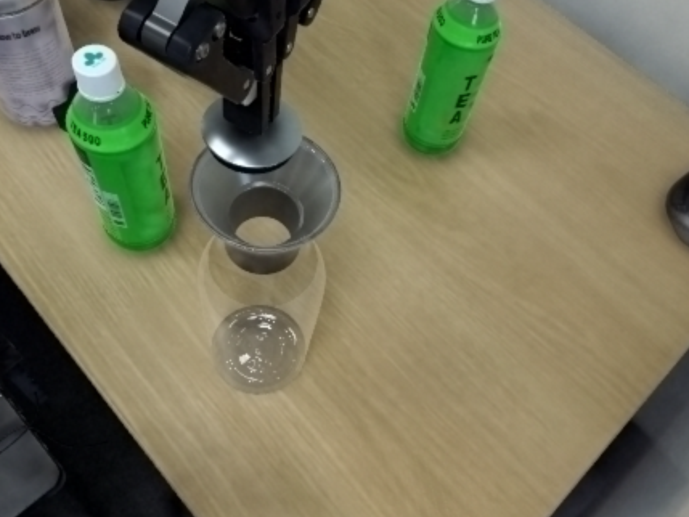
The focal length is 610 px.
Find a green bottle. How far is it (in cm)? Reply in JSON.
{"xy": [477, 39], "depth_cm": 55.1}
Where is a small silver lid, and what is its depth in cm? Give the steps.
Position in the image: (272, 156)
Opposite edges: (202, 134), (301, 137)
Size in the image = √((301 − 202)² + (137 − 134)²) = 99 px
Real size ≈ 4.9 cm
Distance from the camera = focal length × real size / size in the image = 610 × 4.9 / 99 = 30.2 cm
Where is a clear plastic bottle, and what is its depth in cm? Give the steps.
Position in the image: (277, 323)
Opposite edges: (201, 301), (319, 311)
Size in the image = √((319 − 201)² + (311 − 301)²) = 118 px
Real size ≈ 8.0 cm
Distance from the camera = focal length × real size / size in the image = 610 × 8.0 / 118 = 41.4 cm
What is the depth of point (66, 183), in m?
0.610
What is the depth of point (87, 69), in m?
0.411
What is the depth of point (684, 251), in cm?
66.4
